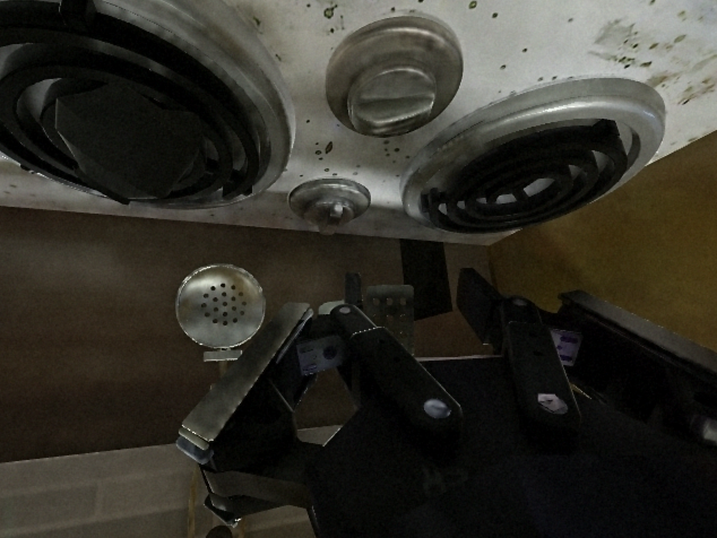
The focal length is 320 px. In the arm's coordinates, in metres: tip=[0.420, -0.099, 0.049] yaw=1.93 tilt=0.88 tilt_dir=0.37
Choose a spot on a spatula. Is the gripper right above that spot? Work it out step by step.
Spatula: pixel (398, 291)
Where the gripper would land: (395, 171)
Gap right in the picture ≈ -0.002 m
Gap up in the picture ≈ -0.023 m
Picture right, in the arm's axes = (cos(yaw), sin(yaw)) = (cos(1.93), sin(1.93)) = (-0.352, 0.936)
Picture up, in the arm's axes = (-sin(yaw), cos(yaw)) = (-0.936, -0.352)
Move = gap right × picture right + gap up × picture up = -0.002 × (-0.352, 0.936) + (-0.023) × (-0.936, -0.352) = (0.022, 0.006) m
Target = tip + move = (0.420, -0.099) + (0.022, 0.006) = (0.442, -0.093) m
Distance to move = √(0.022² + 0.006²) = 0.023 m
Lined up (within 0.02 m)? 0.023 ≥ 0.02, so no
